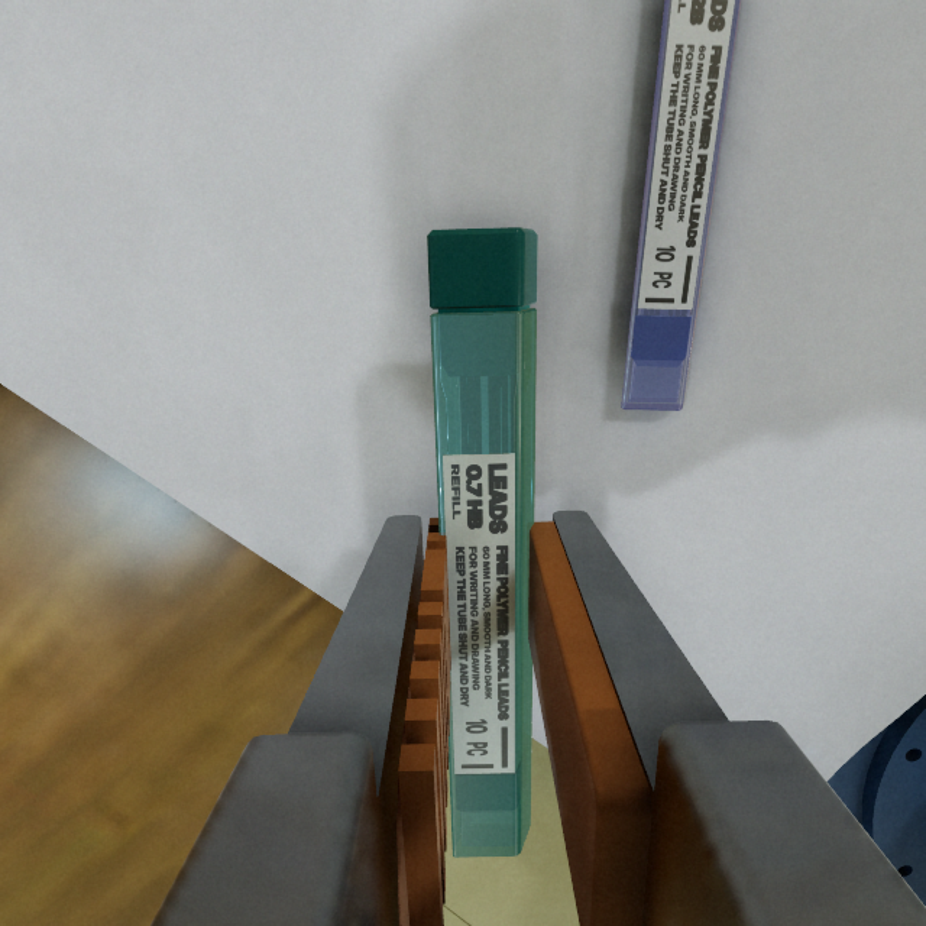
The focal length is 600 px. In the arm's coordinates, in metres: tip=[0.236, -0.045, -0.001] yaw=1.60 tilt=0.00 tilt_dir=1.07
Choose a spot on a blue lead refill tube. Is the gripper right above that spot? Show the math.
Blue lead refill tube: pixel (693, 145)
Spot straight below the gripper: (480, 499)
Gap right in the picture ≈ 0.027 m
Gap up in the picture ≈ 0.048 m
Picture right, in the arm's axes = (cos(yaw), sin(yaw)) = (cos(1.60), sin(1.60)) = (-0.029, 1.000)
Picture up, in the arm's axes = (-sin(yaw), cos(yaw)) = (-1.000, -0.029)
Move = gap right × picture right + gap up × picture up = 0.027 × (-0.029, 1.000) + 0.048 × (-1.000, -0.029) = (-0.049, 0.026) m
New position = tip + move = (0.236, -0.045) + (-0.049, 0.026) = (0.187, -0.019) m
Distance to move = √((-0.049)² + 0.026²) = 0.055 m
Lined up (within 0.02 m)? 0.055 ≥ 0.02, so no
